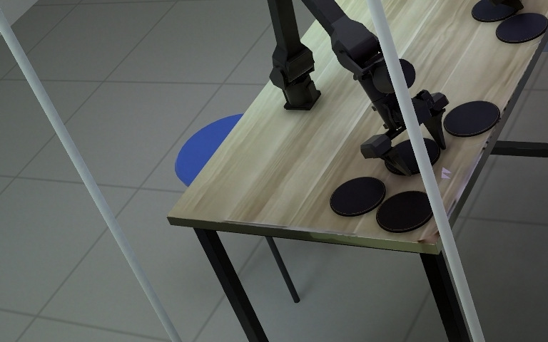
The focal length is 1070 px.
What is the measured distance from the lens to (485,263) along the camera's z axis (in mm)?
2842

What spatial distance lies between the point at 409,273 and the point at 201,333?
0.602 m

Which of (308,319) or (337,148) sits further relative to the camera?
(308,319)

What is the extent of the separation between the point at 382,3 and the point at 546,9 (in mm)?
422

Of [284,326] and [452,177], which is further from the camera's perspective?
[284,326]

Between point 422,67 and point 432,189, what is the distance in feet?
2.176

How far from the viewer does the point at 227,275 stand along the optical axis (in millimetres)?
2278

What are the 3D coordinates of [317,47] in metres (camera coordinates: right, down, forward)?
(0.102, -0.292, 2.518)

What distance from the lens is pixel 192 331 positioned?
300.8cm

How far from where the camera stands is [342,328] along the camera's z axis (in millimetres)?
2827

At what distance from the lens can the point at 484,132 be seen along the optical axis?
205.3 centimetres

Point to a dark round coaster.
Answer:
[529, 23]

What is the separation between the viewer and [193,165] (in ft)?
9.288

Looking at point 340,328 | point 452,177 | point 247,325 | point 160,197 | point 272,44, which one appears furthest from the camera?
point 272,44

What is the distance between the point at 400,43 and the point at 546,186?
833 mm

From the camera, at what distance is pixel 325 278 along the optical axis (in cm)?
300.2

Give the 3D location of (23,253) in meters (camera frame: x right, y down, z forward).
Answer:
(-0.838, 0.276, 3.582)

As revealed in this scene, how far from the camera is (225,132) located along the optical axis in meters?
2.905
